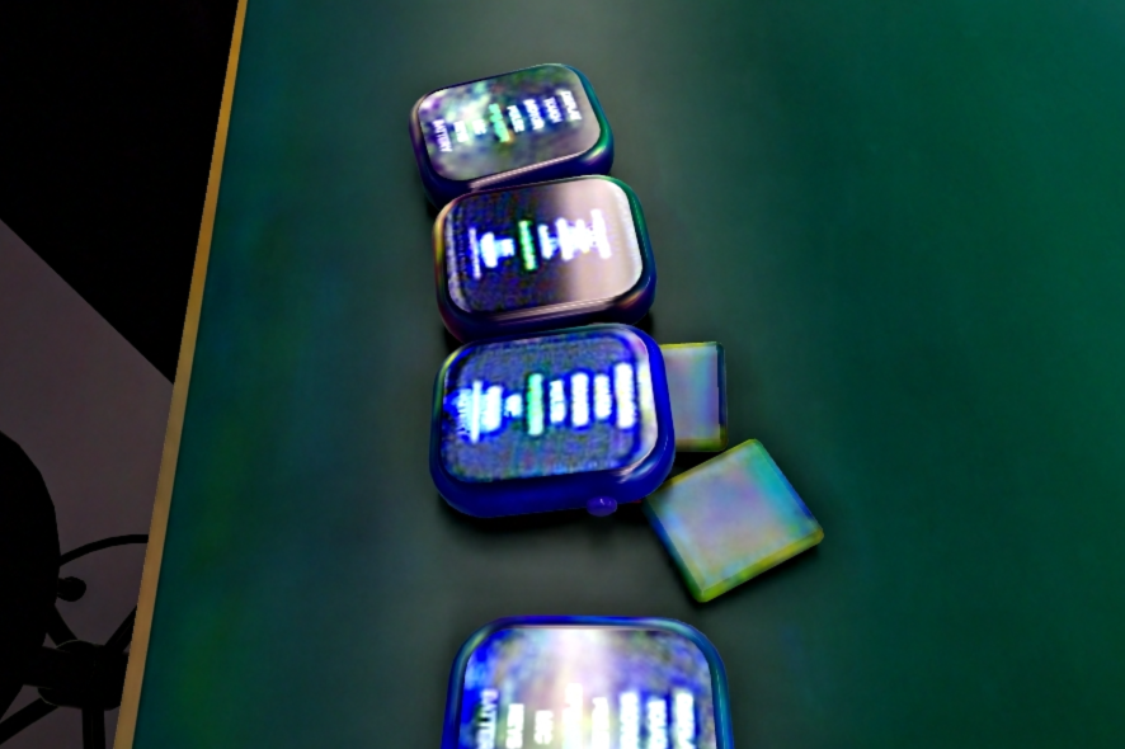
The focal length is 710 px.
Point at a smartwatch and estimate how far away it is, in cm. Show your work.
Location: (502, 262)
Endpoints: (434, 270), (651, 245)
Span in pixels = √((651 - 434)² + (270 - 245)²) = 218 px
Real span ≈ 5.0 cm
Distance from the camera = focal length · real span / span in pixels = 710 · 5.0 / 218 = 16.3 cm
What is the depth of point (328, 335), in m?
0.173
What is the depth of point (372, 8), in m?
0.223
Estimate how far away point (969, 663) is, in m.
0.141
